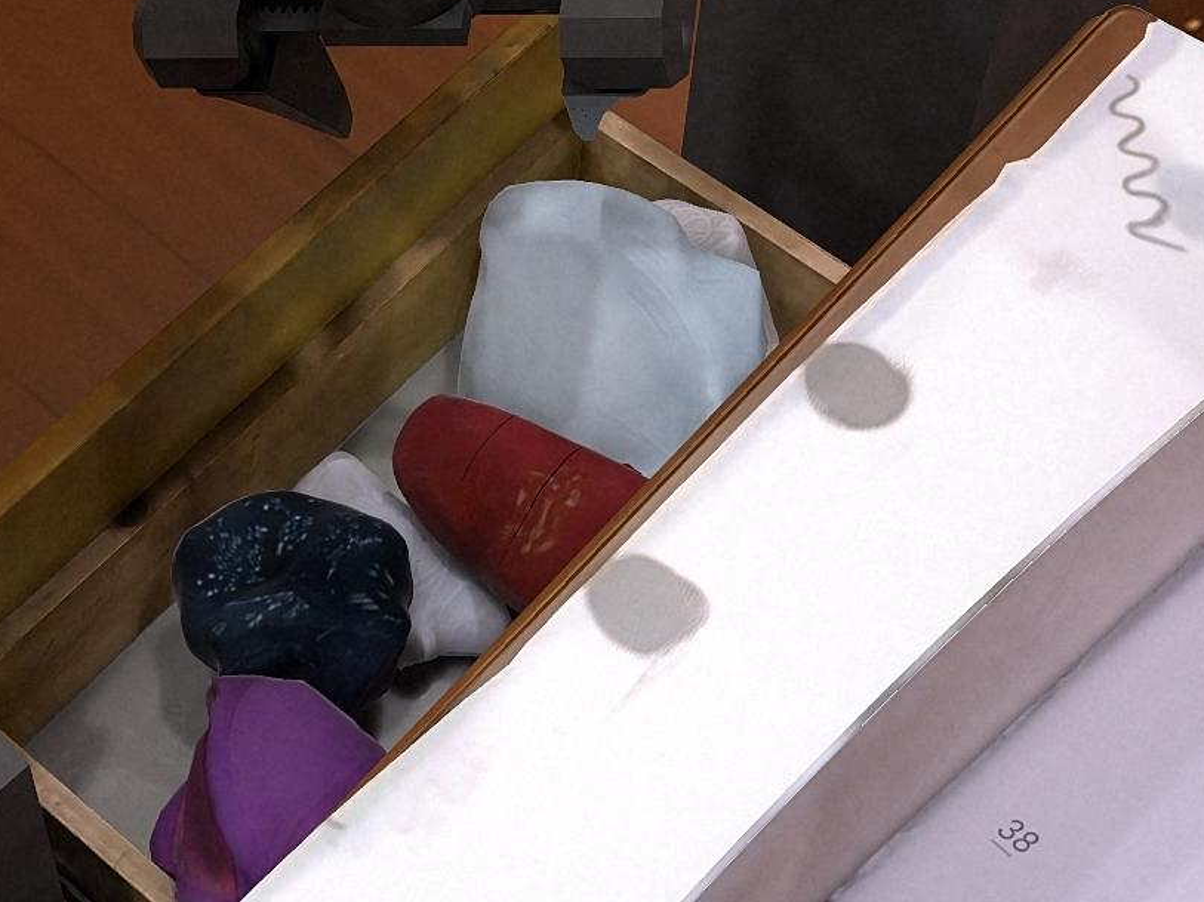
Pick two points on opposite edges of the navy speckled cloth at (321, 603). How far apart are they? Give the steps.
Physical size ≈ 9.4 cm
Edges: (173, 555), (409, 632)
Apparent size = sqrt((409 - 173)^2 + (632 - 555)^2) = 248 px
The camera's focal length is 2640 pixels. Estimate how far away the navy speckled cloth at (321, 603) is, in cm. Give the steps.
Distance from the camera = focal length * physical size / apparent size = 2640 * 9.4 / 248 = 100.1 cm
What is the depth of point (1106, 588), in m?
0.728
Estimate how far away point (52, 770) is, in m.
0.981
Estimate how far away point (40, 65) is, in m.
1.534
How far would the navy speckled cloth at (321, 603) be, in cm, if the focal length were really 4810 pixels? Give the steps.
Distance from the camera = focal length * physical size / apparent size = 4810 * 9.4 / 248 = 182.3 cm
